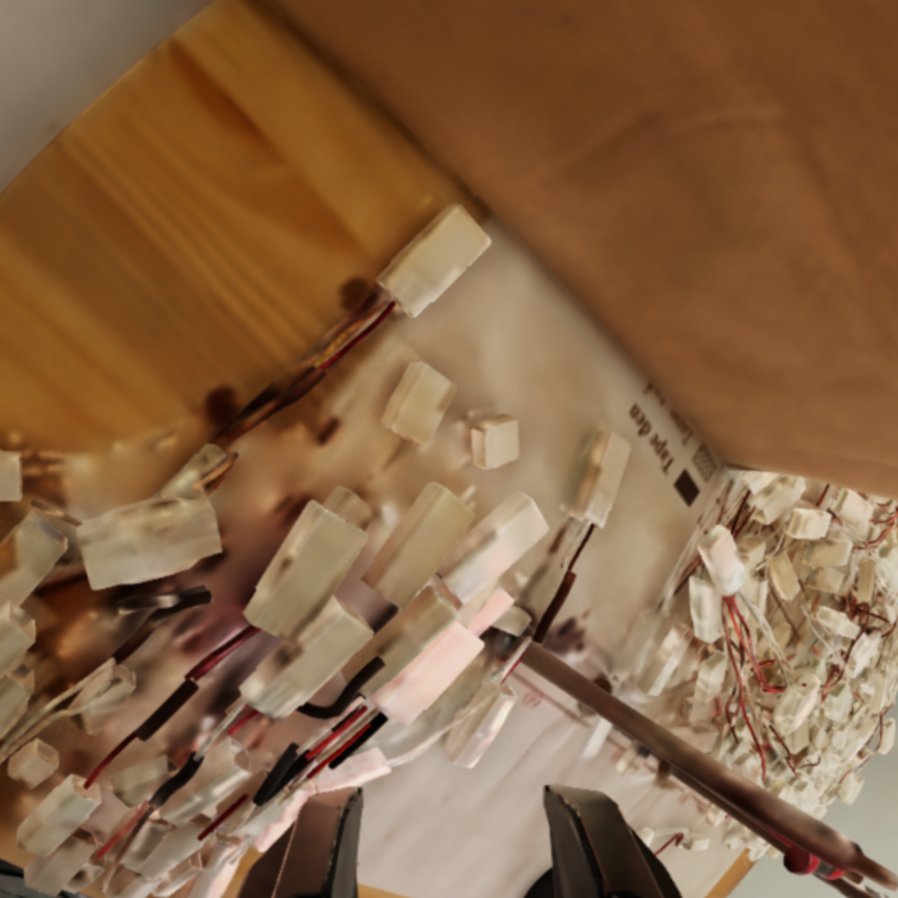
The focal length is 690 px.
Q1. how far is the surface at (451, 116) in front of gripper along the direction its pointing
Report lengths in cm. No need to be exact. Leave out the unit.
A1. 3

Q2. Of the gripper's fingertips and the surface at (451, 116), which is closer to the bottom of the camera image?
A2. the gripper's fingertips

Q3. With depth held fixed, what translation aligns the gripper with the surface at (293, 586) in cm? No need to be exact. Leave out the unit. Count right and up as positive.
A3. [-3, 5]

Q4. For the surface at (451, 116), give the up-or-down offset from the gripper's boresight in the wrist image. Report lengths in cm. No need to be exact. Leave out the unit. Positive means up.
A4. 16

